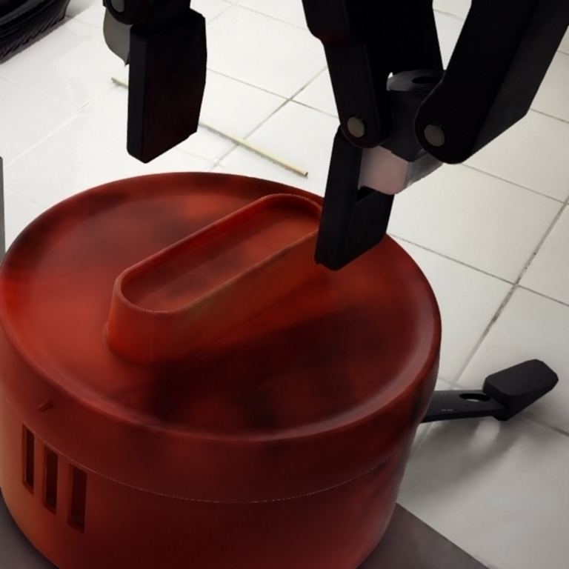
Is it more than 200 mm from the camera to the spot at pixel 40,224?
yes
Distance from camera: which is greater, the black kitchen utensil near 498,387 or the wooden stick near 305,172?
the wooden stick
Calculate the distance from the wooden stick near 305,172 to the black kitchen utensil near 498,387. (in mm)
around 240 mm
